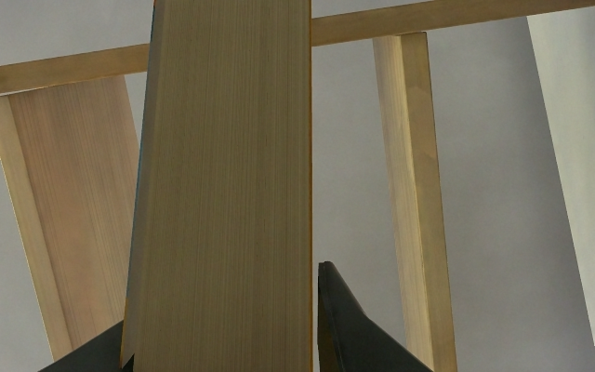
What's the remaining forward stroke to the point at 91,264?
14.1 centimeters

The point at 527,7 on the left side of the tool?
no

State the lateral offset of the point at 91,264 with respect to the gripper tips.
12.8 centimeters left

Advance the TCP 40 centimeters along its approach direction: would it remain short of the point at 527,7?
no

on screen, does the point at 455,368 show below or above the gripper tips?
below

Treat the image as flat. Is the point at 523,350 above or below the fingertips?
below

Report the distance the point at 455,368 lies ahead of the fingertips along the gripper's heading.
7.3 centimeters

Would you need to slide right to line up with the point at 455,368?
yes

